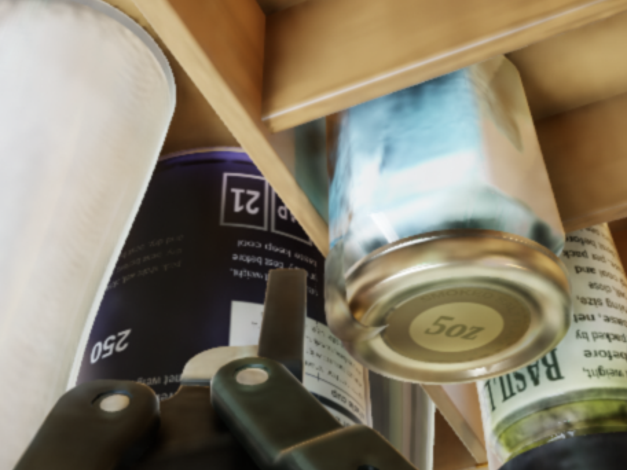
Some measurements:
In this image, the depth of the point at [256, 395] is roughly 11.0 cm.
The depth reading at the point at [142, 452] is 10.6 cm.
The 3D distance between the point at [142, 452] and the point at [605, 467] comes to 10.8 cm.
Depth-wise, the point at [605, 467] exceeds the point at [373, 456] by 7.9 cm.
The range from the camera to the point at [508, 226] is 16.2 cm.
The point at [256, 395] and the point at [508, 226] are 7.4 cm apart.
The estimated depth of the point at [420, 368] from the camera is 18.2 cm.
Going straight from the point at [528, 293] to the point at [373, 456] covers 7.8 cm.
